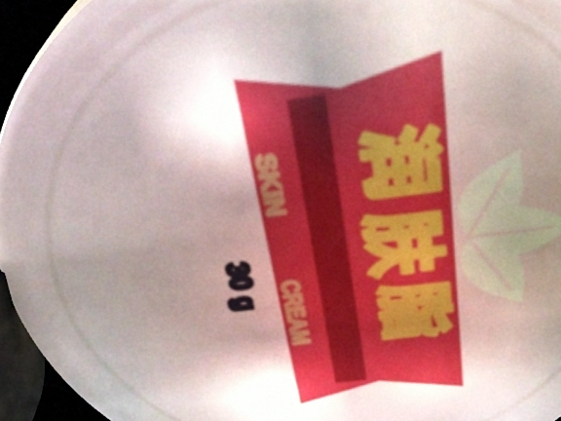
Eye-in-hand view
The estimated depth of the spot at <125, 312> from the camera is 10.3 cm.
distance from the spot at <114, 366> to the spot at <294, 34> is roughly 4.9 cm
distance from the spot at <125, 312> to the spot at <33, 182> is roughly 2.0 cm
